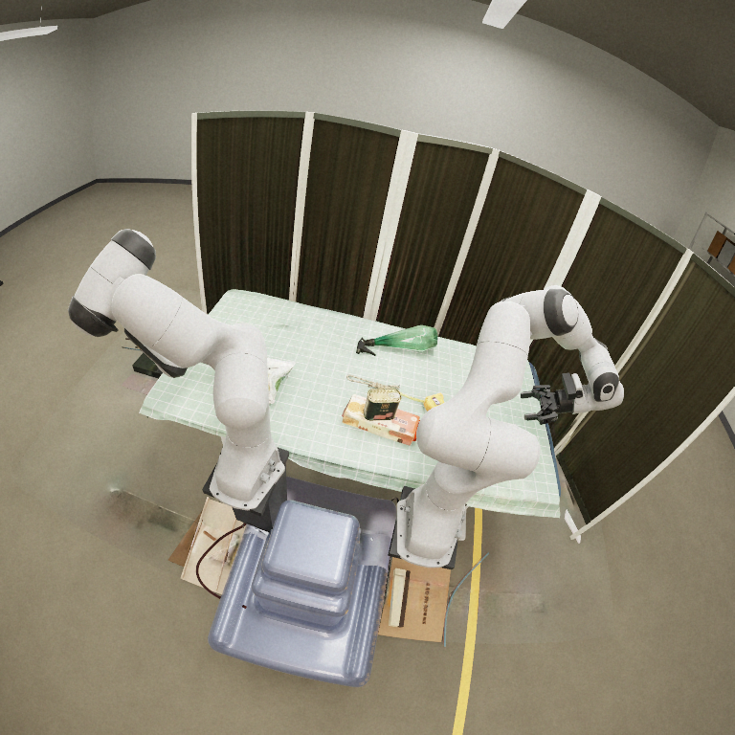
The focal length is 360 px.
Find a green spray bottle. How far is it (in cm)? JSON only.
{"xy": [415, 336], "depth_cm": 134.5}
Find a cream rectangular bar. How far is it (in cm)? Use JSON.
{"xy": [400, 598], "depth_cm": 132.5}
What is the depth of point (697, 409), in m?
1.019
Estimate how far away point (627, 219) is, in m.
1.113
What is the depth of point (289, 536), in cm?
78.5
